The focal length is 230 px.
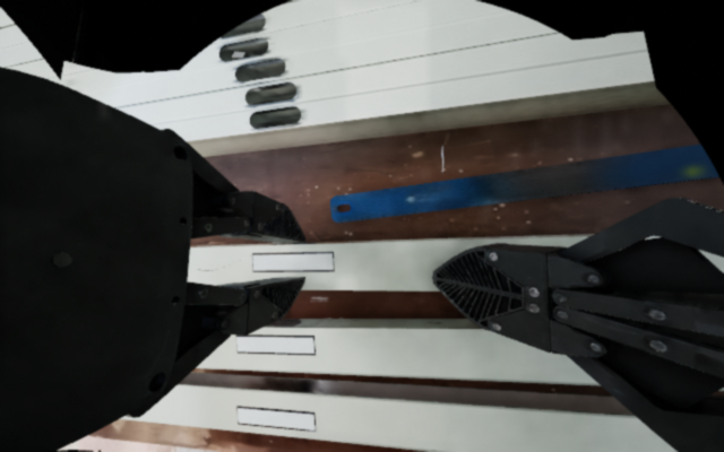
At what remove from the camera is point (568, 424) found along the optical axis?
0.550ft

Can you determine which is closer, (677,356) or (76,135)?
(76,135)

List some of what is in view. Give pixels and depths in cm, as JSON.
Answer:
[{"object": "long white aluminium profile", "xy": [144, 90], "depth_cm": 20.2}, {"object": "blue saw blade", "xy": [688, 168], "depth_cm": 16.6}]

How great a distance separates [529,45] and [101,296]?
234 millimetres

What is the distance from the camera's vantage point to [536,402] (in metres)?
0.187

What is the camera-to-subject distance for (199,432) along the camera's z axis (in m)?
0.246

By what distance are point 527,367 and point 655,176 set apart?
169 mm

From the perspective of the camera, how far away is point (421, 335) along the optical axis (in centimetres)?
18.5

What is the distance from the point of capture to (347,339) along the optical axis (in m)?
0.195

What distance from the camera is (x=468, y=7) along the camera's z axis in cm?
15.5

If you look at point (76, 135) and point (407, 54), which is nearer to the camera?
point (76, 135)

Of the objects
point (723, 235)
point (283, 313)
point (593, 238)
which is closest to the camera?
point (723, 235)

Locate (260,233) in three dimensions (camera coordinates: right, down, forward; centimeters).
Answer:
(-5.9, 0.4, 13.5)

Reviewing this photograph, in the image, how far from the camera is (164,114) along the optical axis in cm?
19.8

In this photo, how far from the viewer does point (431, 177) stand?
0.200 m

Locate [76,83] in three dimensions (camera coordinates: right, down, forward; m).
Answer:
(-0.265, -0.133, 0.215)

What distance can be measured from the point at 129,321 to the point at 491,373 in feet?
0.706

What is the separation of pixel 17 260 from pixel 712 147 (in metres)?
0.084
